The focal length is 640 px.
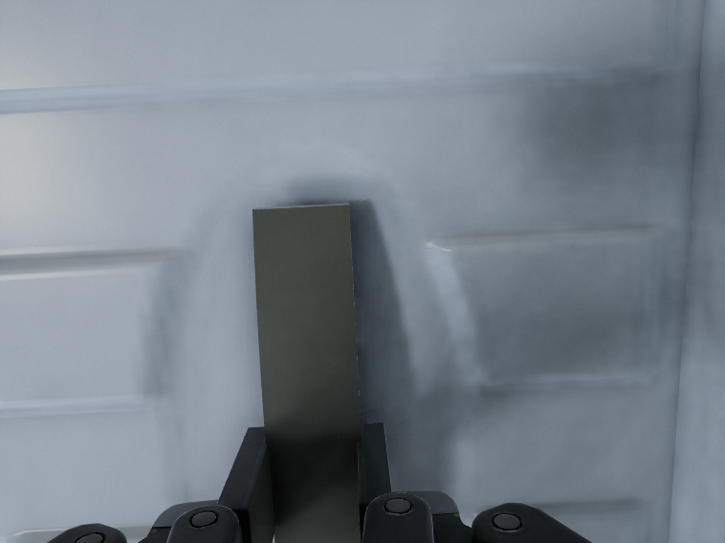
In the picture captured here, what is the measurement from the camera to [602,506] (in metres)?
0.172

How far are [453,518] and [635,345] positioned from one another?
70 millimetres

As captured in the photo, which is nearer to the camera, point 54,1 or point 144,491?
point 54,1

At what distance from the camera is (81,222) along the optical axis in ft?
0.503

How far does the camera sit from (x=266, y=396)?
146 mm

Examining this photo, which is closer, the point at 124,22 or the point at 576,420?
the point at 124,22

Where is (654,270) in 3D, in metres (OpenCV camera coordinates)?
(0.071, 0.000, 0.156)

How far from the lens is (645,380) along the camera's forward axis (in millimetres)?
165

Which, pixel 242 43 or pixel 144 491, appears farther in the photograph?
pixel 144 491

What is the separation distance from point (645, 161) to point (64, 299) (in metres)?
0.142

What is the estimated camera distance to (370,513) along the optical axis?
4.42 inches

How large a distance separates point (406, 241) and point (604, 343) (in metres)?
0.055

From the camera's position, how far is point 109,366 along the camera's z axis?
0.159 meters

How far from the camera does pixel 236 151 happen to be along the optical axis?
15.0cm

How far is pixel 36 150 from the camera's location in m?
0.149

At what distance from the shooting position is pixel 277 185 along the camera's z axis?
153mm

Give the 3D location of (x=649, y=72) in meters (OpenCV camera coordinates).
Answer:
(0.066, -0.046, 0.147)

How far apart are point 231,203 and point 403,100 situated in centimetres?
4.7

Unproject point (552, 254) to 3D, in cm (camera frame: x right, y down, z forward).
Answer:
(4.5, -0.4, 15.4)

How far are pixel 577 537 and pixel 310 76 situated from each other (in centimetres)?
10.6

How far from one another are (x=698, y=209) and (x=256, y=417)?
12.2cm
